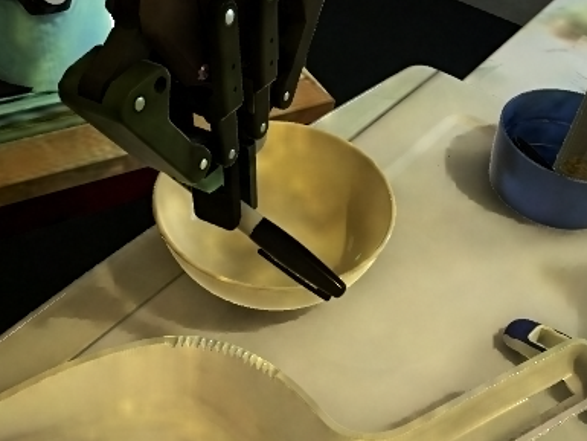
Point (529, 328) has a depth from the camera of three hundred eighty millimetres.
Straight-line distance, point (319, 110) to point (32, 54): three hundred forty-four millimetres.
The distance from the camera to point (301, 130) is four hundred forty-two millimetres.
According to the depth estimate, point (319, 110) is eight hundred seventy-three millimetres from the camera.
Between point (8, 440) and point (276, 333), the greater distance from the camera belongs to point (276, 333).
